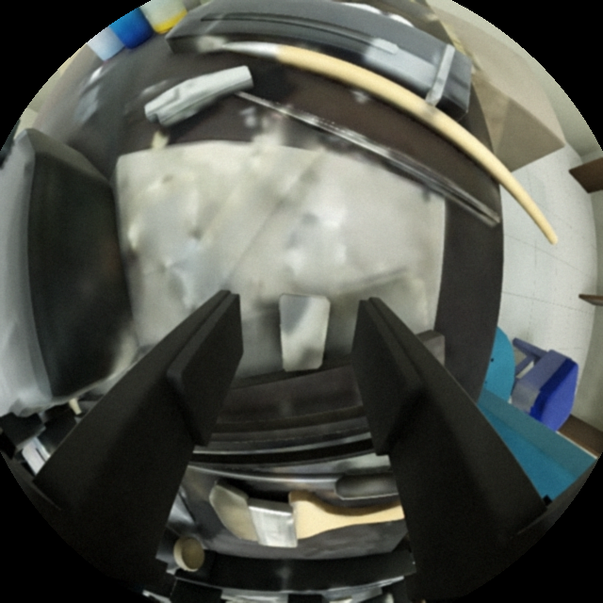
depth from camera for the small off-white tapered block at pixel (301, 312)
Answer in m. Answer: 0.098
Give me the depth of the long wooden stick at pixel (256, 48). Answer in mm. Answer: 87
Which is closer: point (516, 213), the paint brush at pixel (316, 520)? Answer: paint brush at pixel (316, 520)
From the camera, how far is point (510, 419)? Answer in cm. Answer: 33.0
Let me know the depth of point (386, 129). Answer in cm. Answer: 10.3
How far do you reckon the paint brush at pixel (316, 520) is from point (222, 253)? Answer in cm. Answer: 18.4
